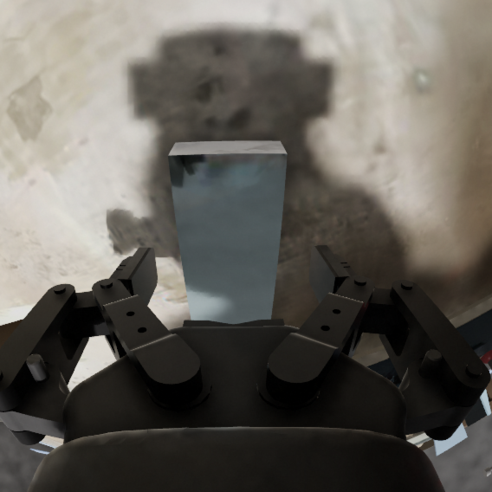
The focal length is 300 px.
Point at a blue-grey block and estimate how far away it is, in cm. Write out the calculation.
Location: (218, 236)
Edge pixels: (177, 232), (280, 232)
Apparent size = 280 - 177 = 103 px
Actual size ≈ 5.0 cm
Depth = focal length × actual size / apparent size = 300 × 5.0 / 103 = 14.6 cm
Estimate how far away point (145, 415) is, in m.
0.052
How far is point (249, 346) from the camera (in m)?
0.075
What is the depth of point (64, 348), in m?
0.093
